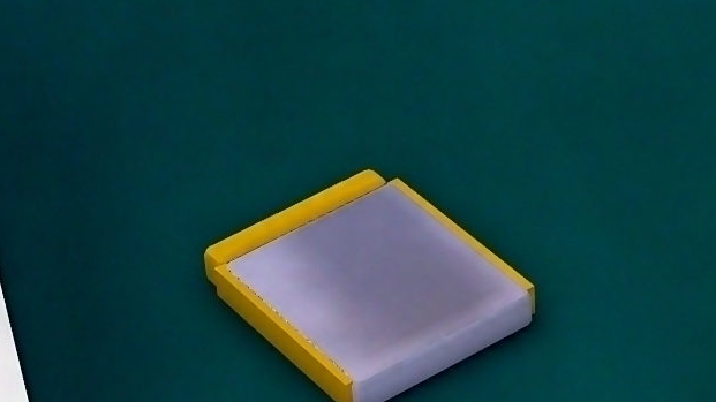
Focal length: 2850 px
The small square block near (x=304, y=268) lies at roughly 29.1 cm from the camera.
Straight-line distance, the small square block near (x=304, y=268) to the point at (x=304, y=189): 2.0 cm.
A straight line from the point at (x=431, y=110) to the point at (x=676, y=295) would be 4.2 cm long.
